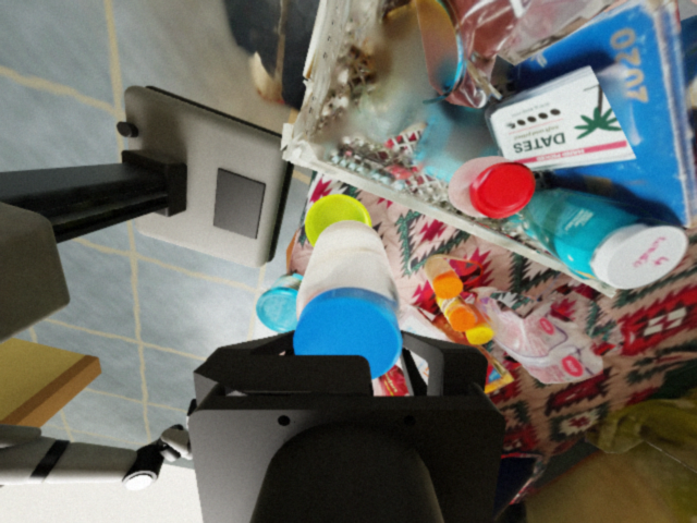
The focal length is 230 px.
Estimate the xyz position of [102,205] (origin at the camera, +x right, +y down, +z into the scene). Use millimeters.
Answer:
(-535, -122, 503)

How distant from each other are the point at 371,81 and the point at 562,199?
13.47 inches

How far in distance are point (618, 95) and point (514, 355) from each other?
1.376ft

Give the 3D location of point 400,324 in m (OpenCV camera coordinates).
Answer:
(0.118, 0.143, 0.529)

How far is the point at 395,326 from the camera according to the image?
0.509ft

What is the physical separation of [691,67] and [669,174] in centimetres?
9.2

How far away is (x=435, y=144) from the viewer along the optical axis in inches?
14.75

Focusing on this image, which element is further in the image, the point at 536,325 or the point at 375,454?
the point at 536,325

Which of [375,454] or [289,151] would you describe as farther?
[289,151]

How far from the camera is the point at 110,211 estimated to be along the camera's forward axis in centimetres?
53.2

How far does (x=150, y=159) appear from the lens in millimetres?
638

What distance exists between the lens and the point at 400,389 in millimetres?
541

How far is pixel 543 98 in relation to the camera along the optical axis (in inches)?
10.90

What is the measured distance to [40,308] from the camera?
334 millimetres

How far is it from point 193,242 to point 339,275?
86.3 cm

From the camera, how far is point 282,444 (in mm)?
75

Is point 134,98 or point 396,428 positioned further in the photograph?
point 134,98
